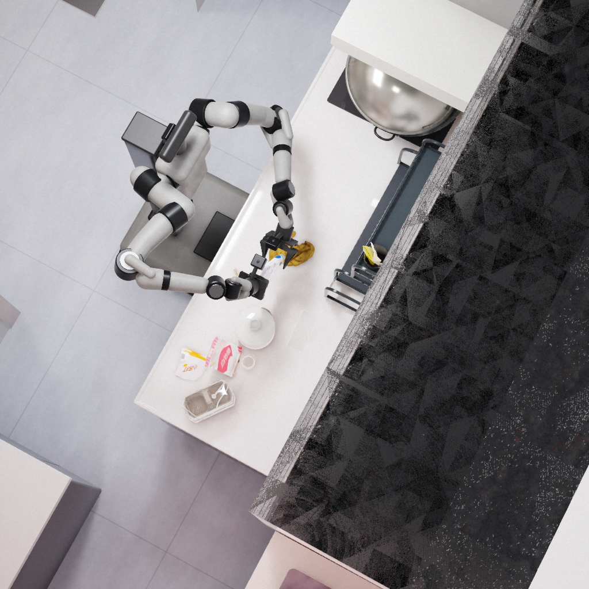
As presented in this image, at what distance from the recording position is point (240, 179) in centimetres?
526.3

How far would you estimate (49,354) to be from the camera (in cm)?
510.6

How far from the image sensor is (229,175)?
5.266 metres

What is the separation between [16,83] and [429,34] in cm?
233.4

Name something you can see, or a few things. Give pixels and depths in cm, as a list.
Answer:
- clear shallow container (305, 326): 429.9 cm
- white lidded pot (259, 328): 419.8 cm

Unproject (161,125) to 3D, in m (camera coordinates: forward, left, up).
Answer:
(4.015, 0.438, 0.559)

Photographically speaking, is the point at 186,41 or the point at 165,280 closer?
the point at 165,280

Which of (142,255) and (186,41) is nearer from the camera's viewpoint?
(142,255)

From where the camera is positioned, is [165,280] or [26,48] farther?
[26,48]

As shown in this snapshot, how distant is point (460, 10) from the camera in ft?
12.130

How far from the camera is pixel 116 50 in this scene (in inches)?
211.79

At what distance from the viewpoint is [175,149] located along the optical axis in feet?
12.554

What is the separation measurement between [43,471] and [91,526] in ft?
2.753

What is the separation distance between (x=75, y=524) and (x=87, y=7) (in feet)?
8.118

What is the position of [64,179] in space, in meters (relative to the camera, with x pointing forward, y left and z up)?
(5.259, 0.996, 0.496)

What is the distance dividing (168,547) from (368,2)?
2405 millimetres

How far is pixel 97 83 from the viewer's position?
534.8 cm

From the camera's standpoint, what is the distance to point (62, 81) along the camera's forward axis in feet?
17.548
